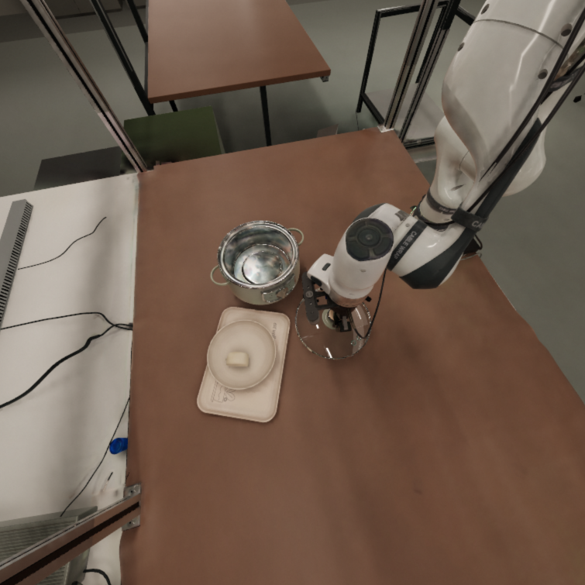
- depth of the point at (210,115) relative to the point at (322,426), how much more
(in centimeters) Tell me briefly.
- Roughly 72.2 cm.
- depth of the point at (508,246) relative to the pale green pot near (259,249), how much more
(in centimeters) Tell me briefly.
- Roughly 93.7 cm.
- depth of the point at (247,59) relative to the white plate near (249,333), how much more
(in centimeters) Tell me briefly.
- Roughly 77.1 cm.
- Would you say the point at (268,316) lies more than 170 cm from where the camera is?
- no
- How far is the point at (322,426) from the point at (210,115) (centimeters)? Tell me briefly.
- 163.5 cm or so.
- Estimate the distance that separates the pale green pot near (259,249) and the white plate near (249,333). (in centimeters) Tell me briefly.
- Roughly 28.9 cm.
